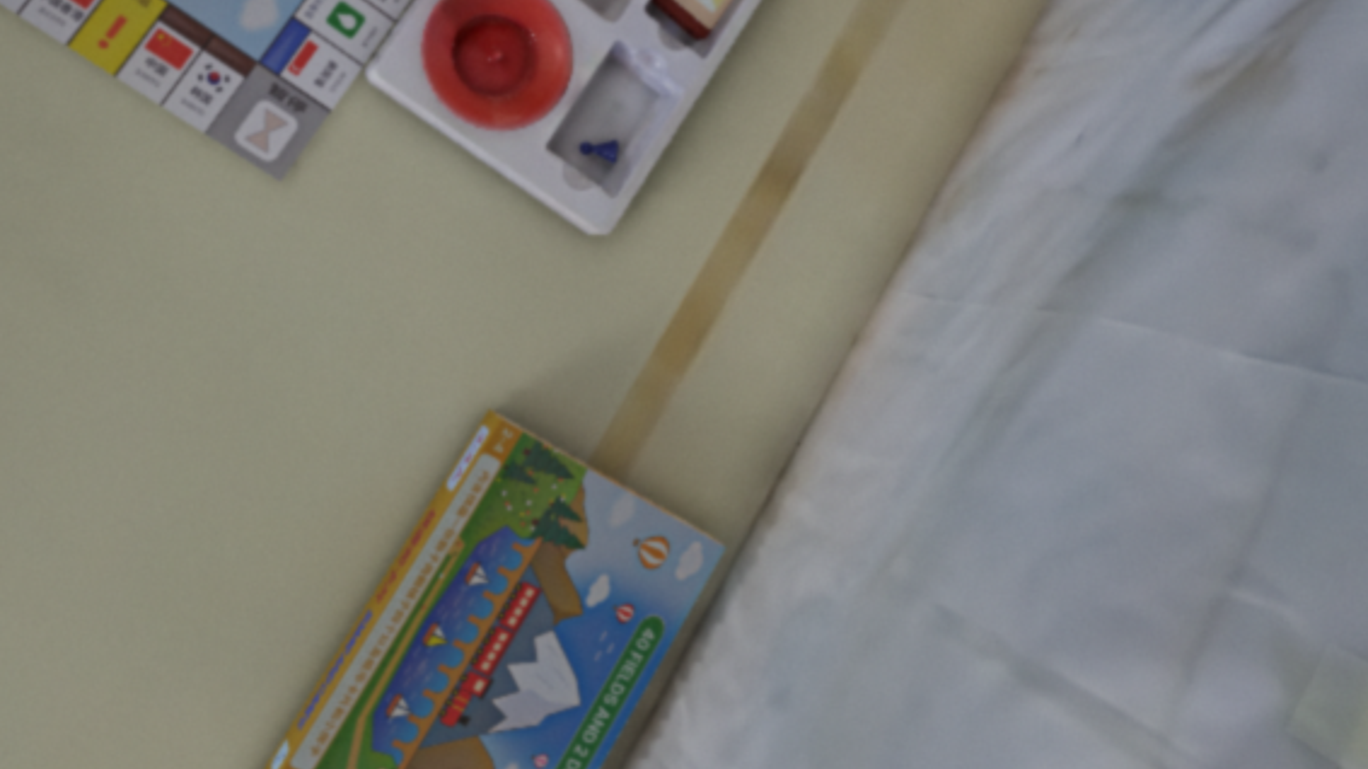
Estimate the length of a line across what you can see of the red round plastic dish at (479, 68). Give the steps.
Actual size ≈ 10.2 cm
Edges: (420, 53), (572, 53)
Apparent size = 572 − 420 = 152 px
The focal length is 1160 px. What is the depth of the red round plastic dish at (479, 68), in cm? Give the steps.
Depth = focal length × actual size / apparent size = 1160 × 10.2 / 152 = 77.8 cm
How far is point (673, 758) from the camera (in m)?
0.840
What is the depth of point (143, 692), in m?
0.735
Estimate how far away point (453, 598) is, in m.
0.774
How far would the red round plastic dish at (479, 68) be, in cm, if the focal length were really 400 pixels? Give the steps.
Depth = focal length × actual size / apparent size = 400 × 10.2 / 152 = 26.8 cm
